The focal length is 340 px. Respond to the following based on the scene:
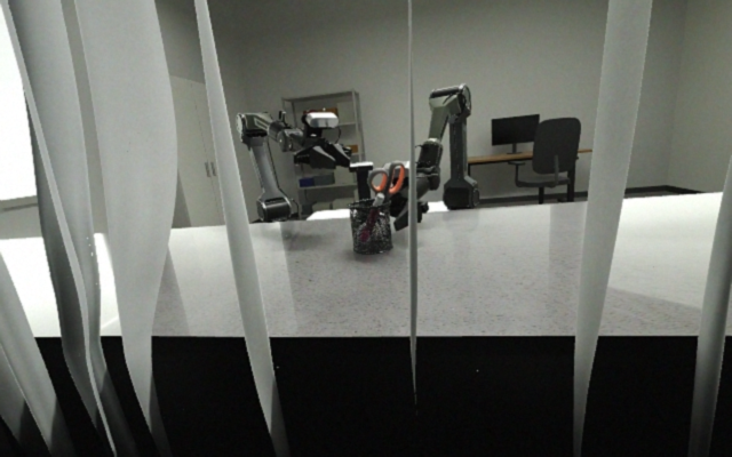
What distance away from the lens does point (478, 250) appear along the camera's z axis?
626mm

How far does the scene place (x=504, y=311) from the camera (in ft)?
1.34

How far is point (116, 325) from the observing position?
478 millimetres

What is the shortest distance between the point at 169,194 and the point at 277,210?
654 mm

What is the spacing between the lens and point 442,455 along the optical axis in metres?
0.43

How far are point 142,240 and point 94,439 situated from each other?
1.244 feet

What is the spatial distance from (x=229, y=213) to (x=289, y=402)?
0.29m

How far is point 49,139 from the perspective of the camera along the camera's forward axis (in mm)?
364

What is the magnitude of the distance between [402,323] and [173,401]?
354mm

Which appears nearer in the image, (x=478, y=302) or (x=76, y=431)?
(x=478, y=302)

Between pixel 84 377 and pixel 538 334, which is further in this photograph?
pixel 84 377

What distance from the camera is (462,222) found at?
840 millimetres

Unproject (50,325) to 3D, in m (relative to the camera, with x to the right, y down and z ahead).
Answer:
(-0.467, 0.143, 0.500)

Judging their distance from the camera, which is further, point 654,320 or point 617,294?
point 617,294

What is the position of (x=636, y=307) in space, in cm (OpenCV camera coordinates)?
(30.9, 9.1, 38.6)

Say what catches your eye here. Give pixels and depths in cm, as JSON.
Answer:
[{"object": "black mesh bin", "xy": [381, 249], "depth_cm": 67.6}]

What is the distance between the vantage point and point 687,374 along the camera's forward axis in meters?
0.36

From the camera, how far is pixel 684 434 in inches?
14.79
